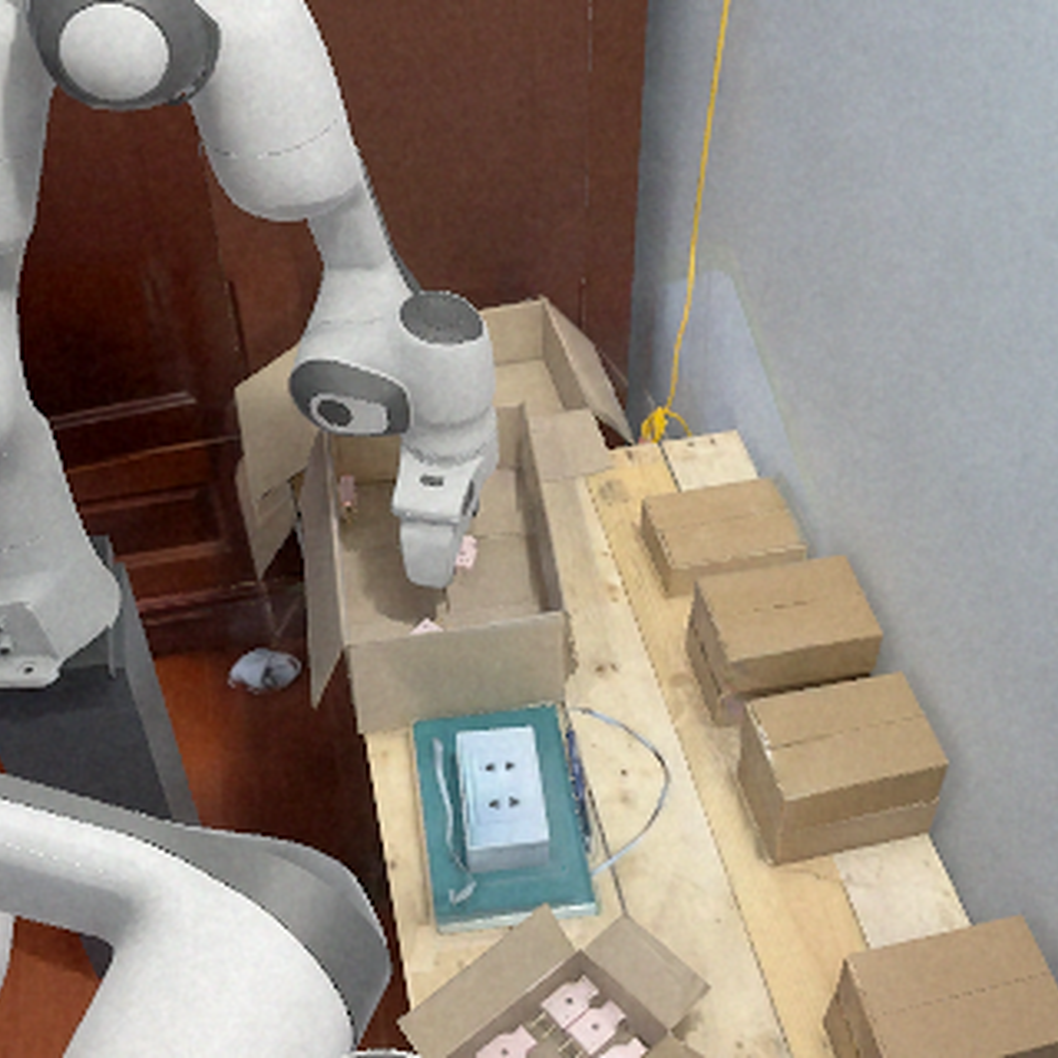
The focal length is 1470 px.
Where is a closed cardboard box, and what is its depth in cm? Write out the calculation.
Position in the image: (808, 745)
Endpoints: (753, 770), (931, 730)
Size in the image = √((931 - 753)² + (770 - 730)²) = 182 px
Real size ≈ 15.2 cm
Depth = focal length × real size / size in the image = 1470 × 15.2 / 182 = 122.8 cm
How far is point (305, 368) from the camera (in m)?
1.264
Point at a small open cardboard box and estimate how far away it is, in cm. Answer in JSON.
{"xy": [633, 950], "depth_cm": 114.0}
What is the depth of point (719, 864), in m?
1.254
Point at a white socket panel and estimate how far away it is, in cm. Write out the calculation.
Position in the image: (517, 788)
Endpoints: (495, 731), (510, 869)
Size in the image = √((510 - 495)² + (869 - 731)²) = 139 px
Real size ≈ 12.2 cm
Depth = focal length × real size / size in the image = 1470 × 12.2 / 139 = 129.0 cm
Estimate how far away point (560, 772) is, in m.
1.301
